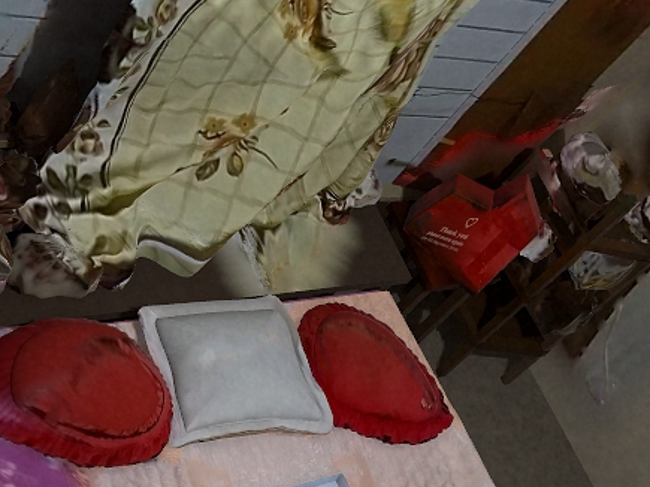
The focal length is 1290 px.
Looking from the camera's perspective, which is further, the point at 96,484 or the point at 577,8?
the point at 577,8

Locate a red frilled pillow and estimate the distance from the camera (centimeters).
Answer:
[59, 395], 280.3 centimeters

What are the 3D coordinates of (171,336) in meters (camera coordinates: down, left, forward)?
(0.221, 0.363, 3.070)

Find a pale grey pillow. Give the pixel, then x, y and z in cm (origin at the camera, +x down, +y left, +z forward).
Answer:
(224, 374), at (30.7, 23.5, 304.3)

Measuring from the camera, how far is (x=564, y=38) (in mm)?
3644

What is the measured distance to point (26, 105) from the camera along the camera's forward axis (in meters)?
3.094

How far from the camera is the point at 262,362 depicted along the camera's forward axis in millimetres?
3105

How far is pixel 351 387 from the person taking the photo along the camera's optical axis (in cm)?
328.0

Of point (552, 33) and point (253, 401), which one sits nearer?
point (253, 401)

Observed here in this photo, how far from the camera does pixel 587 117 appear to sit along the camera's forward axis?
161.69 inches

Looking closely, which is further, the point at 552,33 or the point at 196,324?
the point at 552,33

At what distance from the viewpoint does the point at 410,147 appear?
3.931 m

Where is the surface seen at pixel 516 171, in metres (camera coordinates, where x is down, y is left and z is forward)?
(-0.238, -0.626, 4.209)

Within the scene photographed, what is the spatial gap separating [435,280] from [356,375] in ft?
2.065

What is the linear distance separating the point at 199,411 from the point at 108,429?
24.0 cm

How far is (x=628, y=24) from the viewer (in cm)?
364.0

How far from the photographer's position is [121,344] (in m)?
2.961

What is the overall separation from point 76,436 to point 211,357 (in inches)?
15.32

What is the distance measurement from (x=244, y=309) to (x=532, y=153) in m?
1.320
